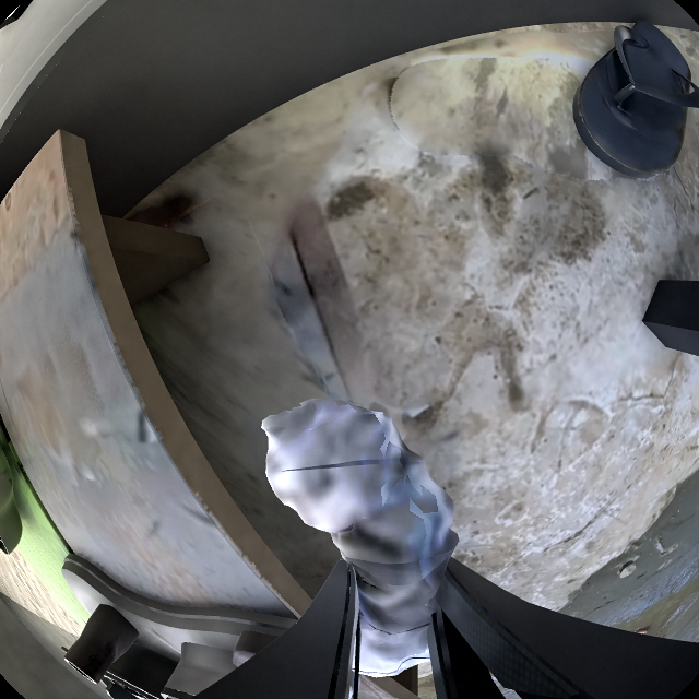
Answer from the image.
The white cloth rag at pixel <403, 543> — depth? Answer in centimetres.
About 5.6 cm
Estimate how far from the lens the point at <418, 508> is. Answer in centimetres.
About 6.2 cm
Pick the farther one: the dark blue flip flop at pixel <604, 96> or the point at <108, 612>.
The dark blue flip flop at pixel <604, 96>
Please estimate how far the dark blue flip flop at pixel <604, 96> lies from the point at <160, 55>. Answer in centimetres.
About 32.2 cm
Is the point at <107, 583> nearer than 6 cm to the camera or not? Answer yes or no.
No
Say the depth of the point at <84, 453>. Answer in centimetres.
About 11.0 cm
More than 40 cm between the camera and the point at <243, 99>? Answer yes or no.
No
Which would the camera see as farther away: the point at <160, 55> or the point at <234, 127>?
The point at <234, 127>
